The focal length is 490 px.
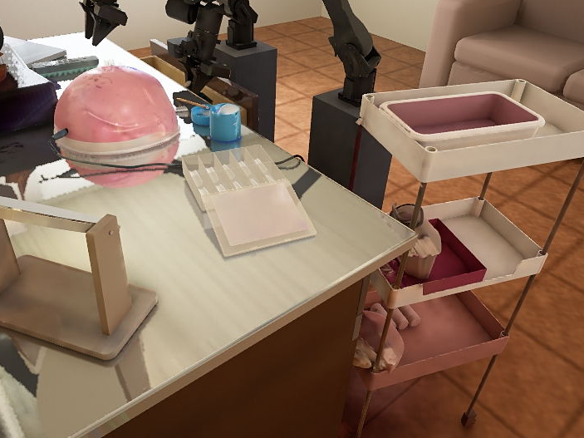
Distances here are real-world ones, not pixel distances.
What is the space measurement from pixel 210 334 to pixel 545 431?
4.092ft

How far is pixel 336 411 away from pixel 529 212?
1.635 meters

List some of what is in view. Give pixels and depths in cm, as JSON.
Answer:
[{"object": "small wooden stand mirror", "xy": [56, 290], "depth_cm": 56.1}, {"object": "pink nail curing lamp", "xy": [98, 105], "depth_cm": 80.4}, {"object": "white trolley", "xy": [453, 330], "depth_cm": 121.1}]

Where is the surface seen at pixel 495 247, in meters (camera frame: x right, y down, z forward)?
(0.446, 0.062, 1.073)

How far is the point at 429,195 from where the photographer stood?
91.15 inches

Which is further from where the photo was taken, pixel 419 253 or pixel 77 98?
pixel 419 253

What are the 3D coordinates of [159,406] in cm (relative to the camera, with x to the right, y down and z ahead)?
(-16.4, 23.2, 60.4)

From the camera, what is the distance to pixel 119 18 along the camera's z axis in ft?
3.446

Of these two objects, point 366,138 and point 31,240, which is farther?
point 366,138

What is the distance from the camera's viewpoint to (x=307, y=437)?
0.986 meters

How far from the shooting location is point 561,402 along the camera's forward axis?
145.0 cm

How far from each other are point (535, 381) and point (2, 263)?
1.507 m

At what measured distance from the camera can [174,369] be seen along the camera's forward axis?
0.497 meters

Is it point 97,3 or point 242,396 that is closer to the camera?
point 242,396

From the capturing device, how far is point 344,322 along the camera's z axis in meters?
0.833

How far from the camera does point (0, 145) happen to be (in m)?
0.841

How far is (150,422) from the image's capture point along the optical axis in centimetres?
60.9

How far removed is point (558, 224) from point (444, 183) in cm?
150.3
